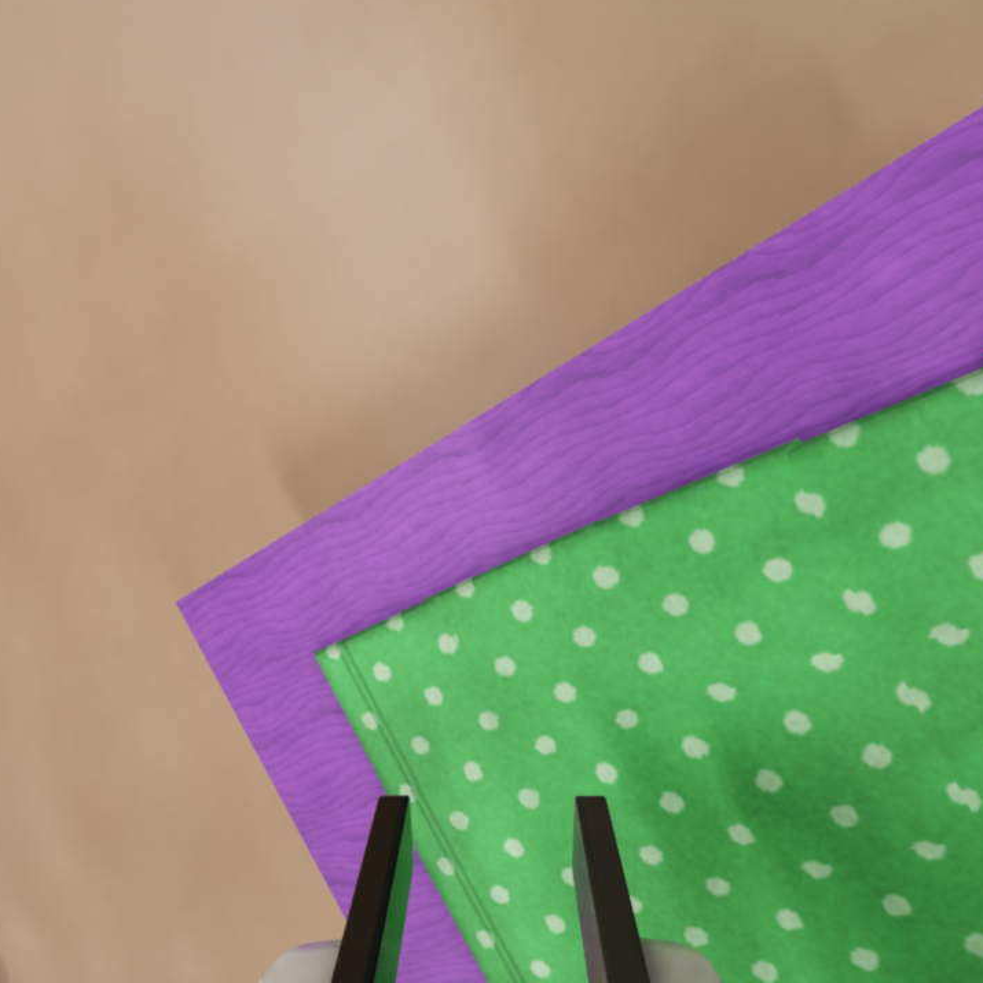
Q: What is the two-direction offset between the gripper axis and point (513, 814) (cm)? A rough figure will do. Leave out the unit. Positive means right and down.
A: [1, 8]
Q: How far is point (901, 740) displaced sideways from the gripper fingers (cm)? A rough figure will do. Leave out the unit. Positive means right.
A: 14
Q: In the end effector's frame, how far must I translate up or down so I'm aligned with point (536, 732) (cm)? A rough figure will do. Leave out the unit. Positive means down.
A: 4
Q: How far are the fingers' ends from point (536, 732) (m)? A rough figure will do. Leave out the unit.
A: 0.09
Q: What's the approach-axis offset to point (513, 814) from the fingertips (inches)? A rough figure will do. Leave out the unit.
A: 3
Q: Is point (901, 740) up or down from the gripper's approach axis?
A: down
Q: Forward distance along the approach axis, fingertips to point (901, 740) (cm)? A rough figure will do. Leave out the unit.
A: 5
